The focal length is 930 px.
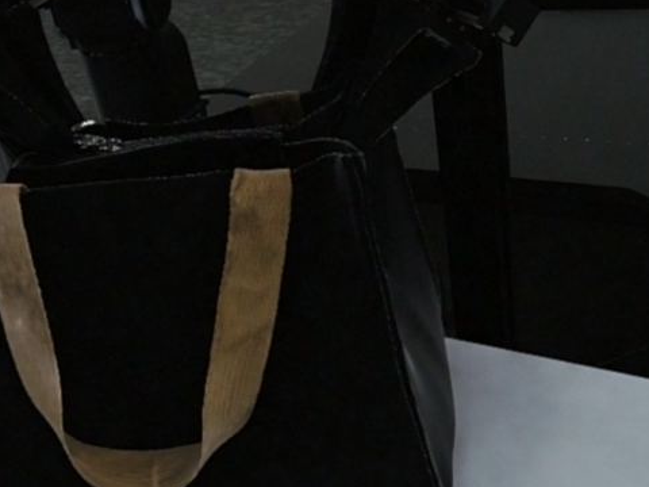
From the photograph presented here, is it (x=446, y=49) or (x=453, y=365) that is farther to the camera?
(x=453, y=365)

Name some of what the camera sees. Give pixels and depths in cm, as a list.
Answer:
- black bag (84, 374): 44.9 cm

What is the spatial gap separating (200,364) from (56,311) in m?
0.075

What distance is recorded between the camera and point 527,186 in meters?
0.717

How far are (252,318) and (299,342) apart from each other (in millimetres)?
26

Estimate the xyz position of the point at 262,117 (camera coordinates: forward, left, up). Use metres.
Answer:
(0.477, 0.032, 0.065)

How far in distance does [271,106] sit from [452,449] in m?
0.197

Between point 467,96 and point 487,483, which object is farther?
point 467,96

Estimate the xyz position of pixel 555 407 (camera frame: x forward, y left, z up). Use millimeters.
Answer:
(524, -122, -88)

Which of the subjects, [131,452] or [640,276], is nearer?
[131,452]

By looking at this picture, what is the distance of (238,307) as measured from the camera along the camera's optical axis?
0.417 m

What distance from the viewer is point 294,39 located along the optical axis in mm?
1112

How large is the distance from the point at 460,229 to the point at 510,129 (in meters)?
0.140

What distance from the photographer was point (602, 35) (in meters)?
0.965

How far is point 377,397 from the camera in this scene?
0.421 m

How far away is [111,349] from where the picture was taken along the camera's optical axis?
0.448 m

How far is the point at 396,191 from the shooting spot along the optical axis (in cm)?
51.2

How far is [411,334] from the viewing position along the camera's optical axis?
49.1 centimetres
